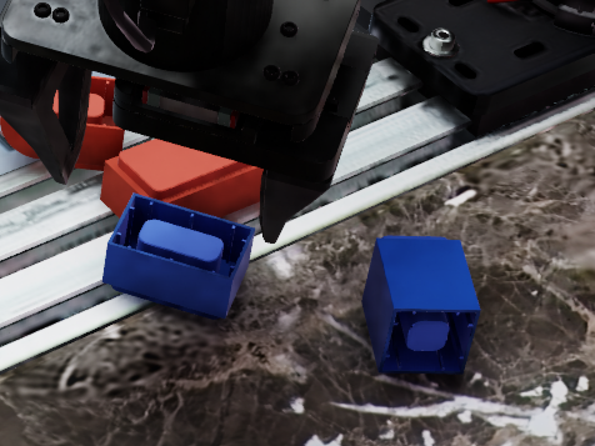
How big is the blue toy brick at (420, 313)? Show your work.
Real size ≈ 5.0 cm
Edge pixels: (420, 373), (422, 236)
Apparent size = sqrt((422 - 420)^2 + (373 - 236)^2) = 137 px
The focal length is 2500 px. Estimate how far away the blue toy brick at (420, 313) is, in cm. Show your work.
Distance = focal length * real size / apparent size = 2500 * 5.0 / 137 = 91.2 cm
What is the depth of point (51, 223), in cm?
94.9
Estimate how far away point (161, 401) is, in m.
0.88
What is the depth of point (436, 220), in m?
0.98
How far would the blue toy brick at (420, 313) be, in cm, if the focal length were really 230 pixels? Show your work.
Distance = focal length * real size / apparent size = 230 * 5.0 / 137 = 8.4 cm
